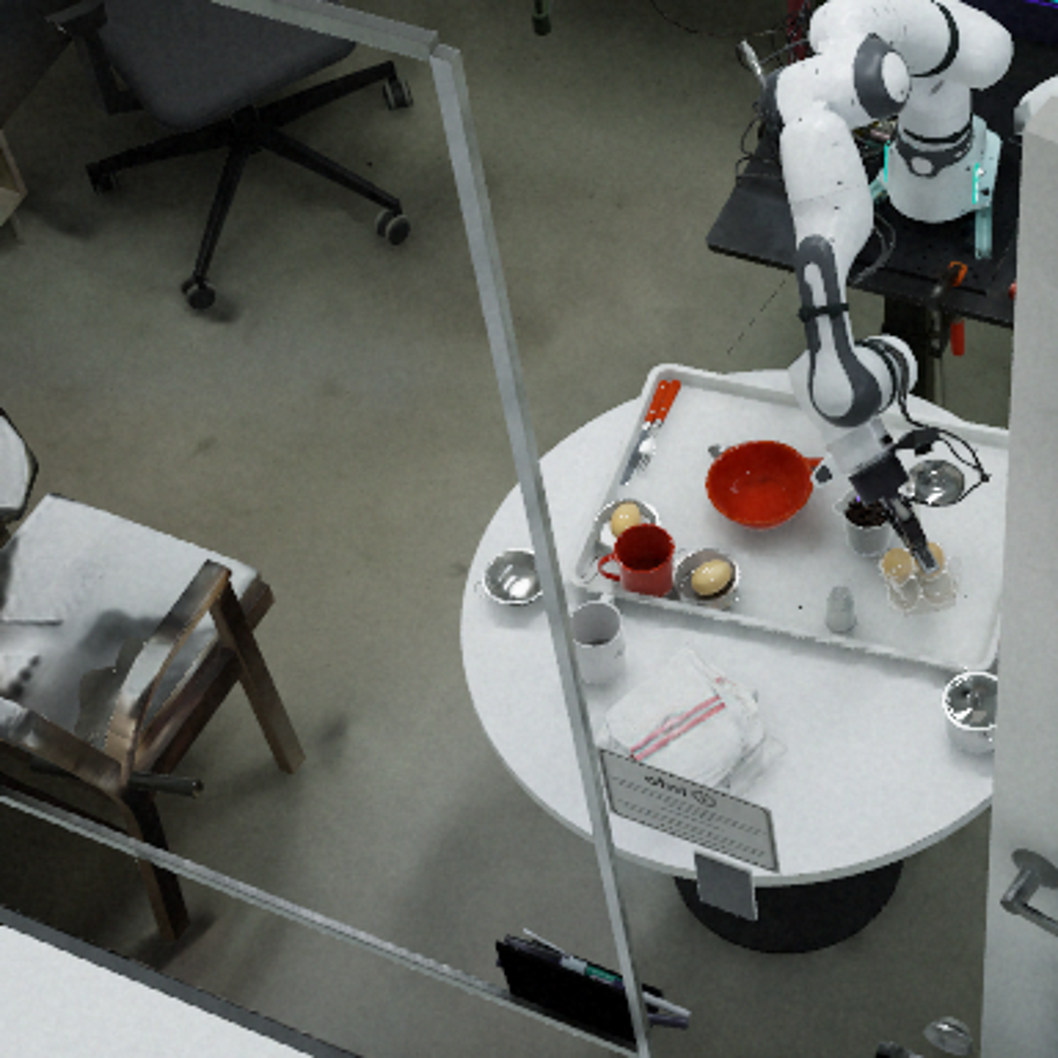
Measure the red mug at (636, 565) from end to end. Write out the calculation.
Actual size ≈ 10.3 cm
Opposite edges: (631, 591), (645, 523)
Size in pixels = sqrt((645 - 631)^2 + (591 - 523)^2) = 69 px
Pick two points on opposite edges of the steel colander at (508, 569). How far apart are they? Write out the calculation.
Actual size ≈ 7.9 cm
Opposite edges: (508, 551), (508, 603)
Size in pixels = 603 - 551 = 52 px
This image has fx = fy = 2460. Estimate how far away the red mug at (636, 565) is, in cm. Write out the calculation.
Distance from the camera = focal length * actual size / size in pixels = 2460 * 10.3 / 69 = 367.2 cm
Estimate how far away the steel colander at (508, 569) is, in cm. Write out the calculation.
Distance from the camera = focal length * actual size / size in pixels = 2460 * 7.9 / 52 = 373.7 cm
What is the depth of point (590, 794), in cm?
281.2
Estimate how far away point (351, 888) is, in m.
4.218
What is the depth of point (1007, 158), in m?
3.998
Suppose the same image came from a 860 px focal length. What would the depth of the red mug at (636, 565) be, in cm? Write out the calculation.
Distance from the camera = focal length * actual size / size in pixels = 860 * 10.3 / 69 = 128.4 cm
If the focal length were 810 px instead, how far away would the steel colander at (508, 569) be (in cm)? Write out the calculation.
Distance from the camera = focal length * actual size / size in pixels = 810 * 7.9 / 52 = 123.1 cm
